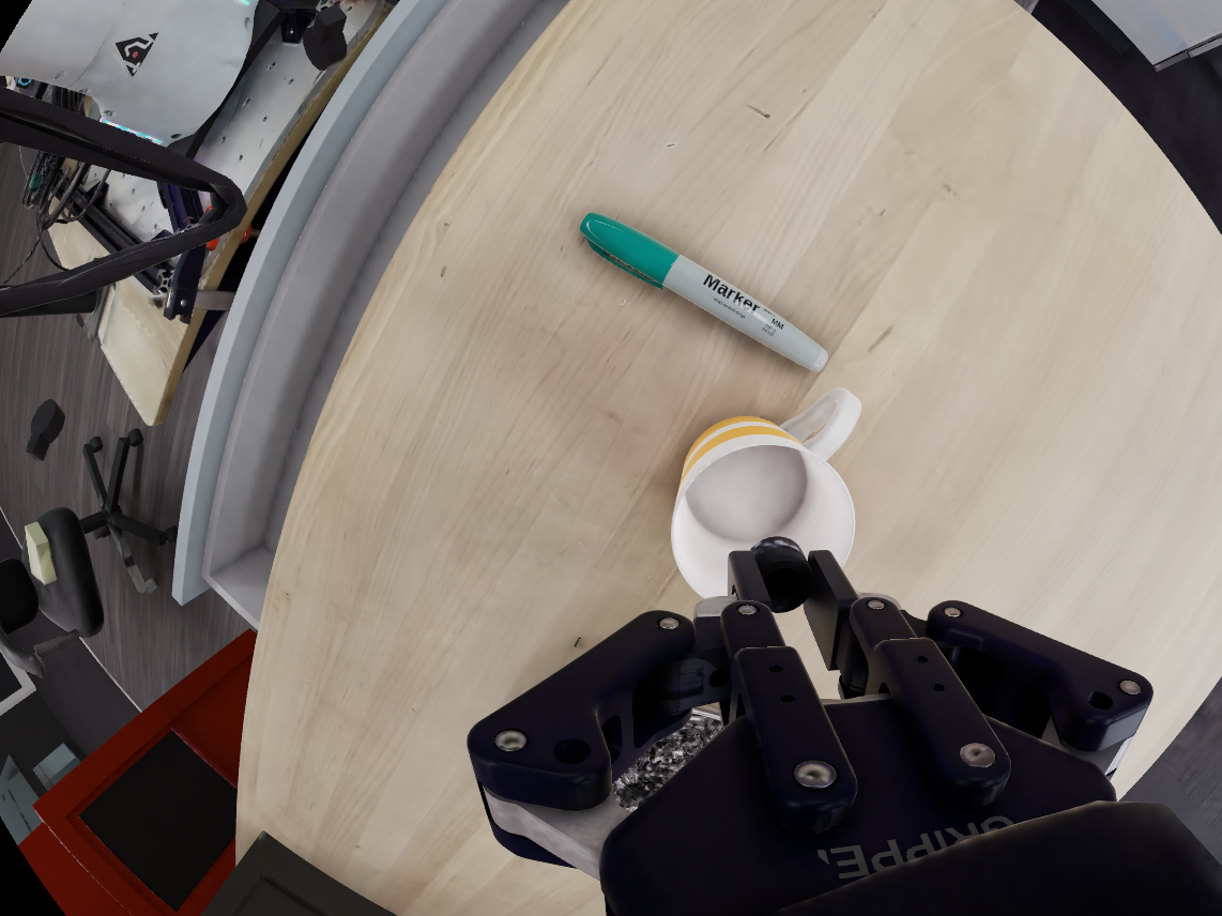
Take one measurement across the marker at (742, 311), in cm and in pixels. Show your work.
Real size ≈ 8.7 cm
Edge pixels: (670, 268), (825, 361)
Apparent size = sqrt((825 - 670)^2 + (361 - 268)^2) = 181 px
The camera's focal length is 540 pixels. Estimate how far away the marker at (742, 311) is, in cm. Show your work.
Depth = focal length * real size / apparent size = 540 * 8.7 / 181 = 26.0 cm
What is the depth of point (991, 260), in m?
0.26
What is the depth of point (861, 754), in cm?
7.3
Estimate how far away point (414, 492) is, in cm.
28.8
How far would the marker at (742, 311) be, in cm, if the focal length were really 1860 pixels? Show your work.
Depth = focal length * real size / apparent size = 1860 * 8.7 / 181 = 89.4 cm
